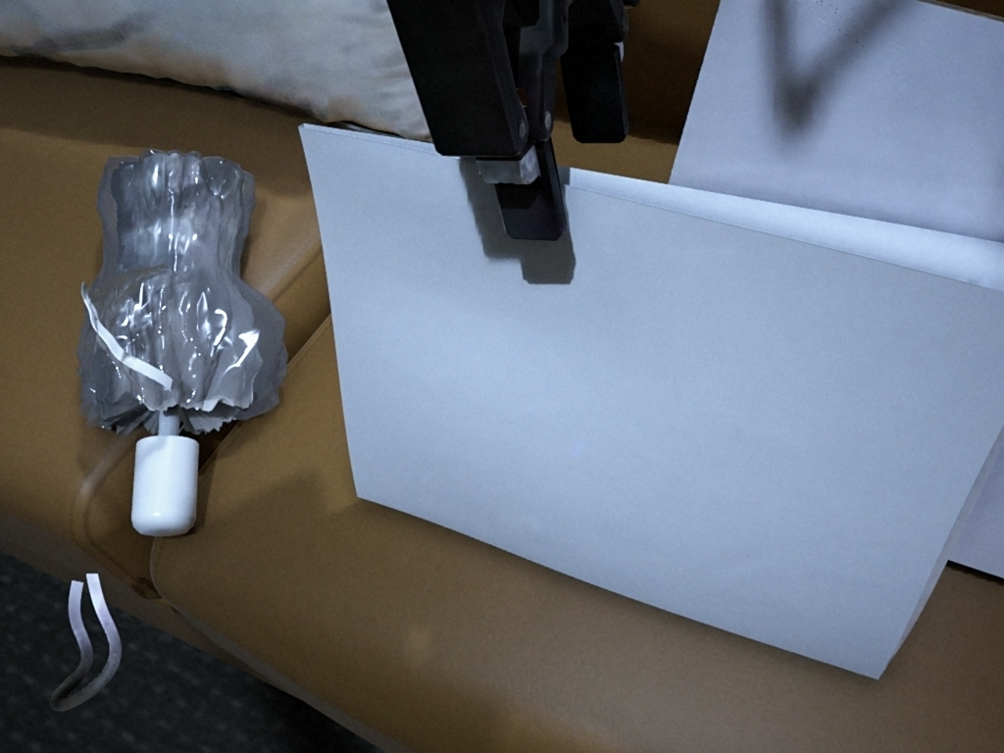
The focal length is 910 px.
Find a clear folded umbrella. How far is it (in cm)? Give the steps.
Location: (166, 365)
Endpoints: (182, 152), (182, 533)
Size in the image = 533 - 152 = 381 px
True size: about 24.8 cm
Distance = focal length * true size / size in the image = 910 * 24.8 / 381 = 59.2 cm
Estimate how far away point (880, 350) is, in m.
0.316
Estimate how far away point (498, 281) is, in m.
0.387
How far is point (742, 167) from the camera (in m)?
0.324
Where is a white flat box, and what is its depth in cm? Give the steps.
Location: (785, 514)
Endpoints: (336, 356), (991, 469)
Size in the image = sqrt((991 - 336)^2 + (469 - 356)^2) = 665 px
True size: about 29.2 cm
Distance = focal length * true size / size in the image = 910 * 29.2 / 665 = 40.0 cm
